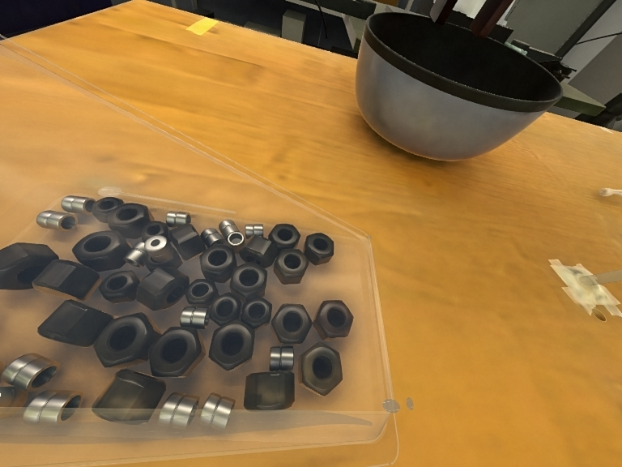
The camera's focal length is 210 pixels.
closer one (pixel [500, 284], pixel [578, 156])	pixel [500, 284]
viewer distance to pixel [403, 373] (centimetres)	10.5
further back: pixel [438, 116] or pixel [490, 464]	pixel [438, 116]
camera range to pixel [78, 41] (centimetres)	22.7
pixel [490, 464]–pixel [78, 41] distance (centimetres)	46.6
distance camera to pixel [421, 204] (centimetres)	18.5
